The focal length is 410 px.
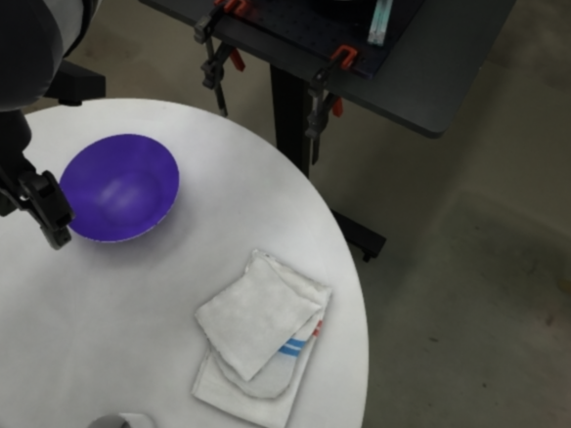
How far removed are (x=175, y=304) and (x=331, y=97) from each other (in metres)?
0.44

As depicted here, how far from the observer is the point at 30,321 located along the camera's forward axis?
0.67 meters

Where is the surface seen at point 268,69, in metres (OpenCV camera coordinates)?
(-0.073, -0.629, 1.795)

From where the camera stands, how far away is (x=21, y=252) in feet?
2.34

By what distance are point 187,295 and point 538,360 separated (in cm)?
120.3

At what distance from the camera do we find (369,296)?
1399 mm

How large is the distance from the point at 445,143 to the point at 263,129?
732mm

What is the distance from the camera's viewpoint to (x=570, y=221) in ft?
4.85

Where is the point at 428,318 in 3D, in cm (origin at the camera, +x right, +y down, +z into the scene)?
(47.9, 34.7, 136.4)

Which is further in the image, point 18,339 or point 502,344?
point 502,344

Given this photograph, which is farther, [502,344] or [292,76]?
[502,344]

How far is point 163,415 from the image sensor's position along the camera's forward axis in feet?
1.99

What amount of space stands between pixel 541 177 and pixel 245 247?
1364mm

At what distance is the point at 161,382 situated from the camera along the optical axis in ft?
2.05

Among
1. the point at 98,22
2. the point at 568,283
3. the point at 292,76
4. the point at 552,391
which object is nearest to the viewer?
the point at 292,76

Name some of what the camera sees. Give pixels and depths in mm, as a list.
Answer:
- white towel (274, 321): 628 mm
- white towels (256, 407): 594 mm
- purple dish (111, 192): 748 mm

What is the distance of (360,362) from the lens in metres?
0.63

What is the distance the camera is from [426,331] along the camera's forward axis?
1.35 meters
